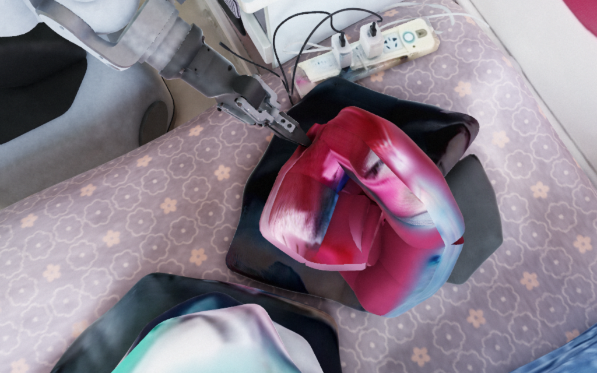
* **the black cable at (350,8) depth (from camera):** 764 millimeters.
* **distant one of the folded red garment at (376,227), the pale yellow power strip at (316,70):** The pale yellow power strip.
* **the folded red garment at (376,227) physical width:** 235 millimeters.
